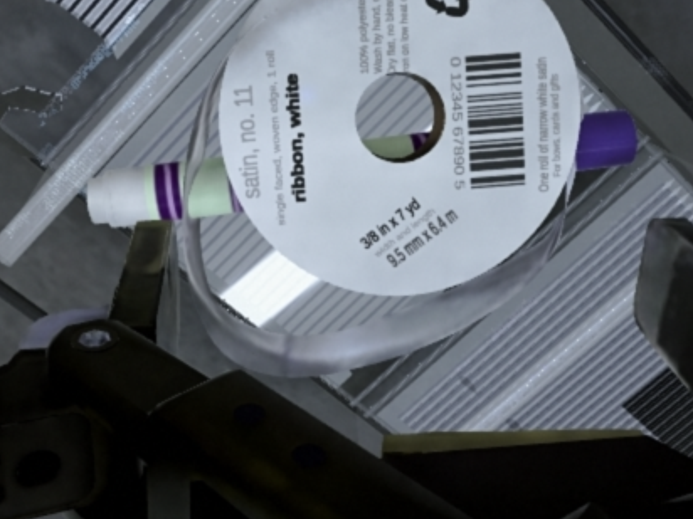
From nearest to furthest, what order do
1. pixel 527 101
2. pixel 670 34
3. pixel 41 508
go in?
pixel 41 508
pixel 527 101
pixel 670 34

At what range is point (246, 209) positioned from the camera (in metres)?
0.199

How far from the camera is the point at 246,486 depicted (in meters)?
0.085

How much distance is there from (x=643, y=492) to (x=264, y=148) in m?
0.123

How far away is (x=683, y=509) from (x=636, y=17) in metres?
0.179

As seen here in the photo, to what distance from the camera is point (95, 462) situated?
0.373 feet

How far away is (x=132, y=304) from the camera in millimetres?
126

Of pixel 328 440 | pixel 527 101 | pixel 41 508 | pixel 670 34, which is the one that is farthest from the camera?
pixel 670 34

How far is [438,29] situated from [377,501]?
0.447ft

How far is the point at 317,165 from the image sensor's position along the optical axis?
199 millimetres

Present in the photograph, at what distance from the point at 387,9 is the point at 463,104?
1.08 inches

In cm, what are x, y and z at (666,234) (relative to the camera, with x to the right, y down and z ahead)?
(5.6, -0.5, 15.9)

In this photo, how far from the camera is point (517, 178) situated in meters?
0.203

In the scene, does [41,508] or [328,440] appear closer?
[328,440]

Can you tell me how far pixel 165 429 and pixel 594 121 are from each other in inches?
6.35

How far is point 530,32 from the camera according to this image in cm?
19.7

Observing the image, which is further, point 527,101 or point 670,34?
point 670,34

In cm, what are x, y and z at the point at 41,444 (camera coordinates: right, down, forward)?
(-3.7, 2.2, 10.8)

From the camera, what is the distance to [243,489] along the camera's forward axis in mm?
85

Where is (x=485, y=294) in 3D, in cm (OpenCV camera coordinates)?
(3.6, 0.9, 23.8)

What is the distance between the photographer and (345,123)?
197mm

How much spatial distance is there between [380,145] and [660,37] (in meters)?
0.079

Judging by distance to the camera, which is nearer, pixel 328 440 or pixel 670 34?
pixel 328 440
